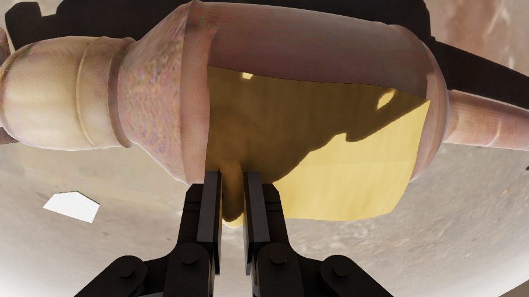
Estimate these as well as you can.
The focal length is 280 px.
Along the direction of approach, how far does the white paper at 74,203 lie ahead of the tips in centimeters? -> 18.5 cm.
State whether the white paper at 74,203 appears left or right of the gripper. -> Left.
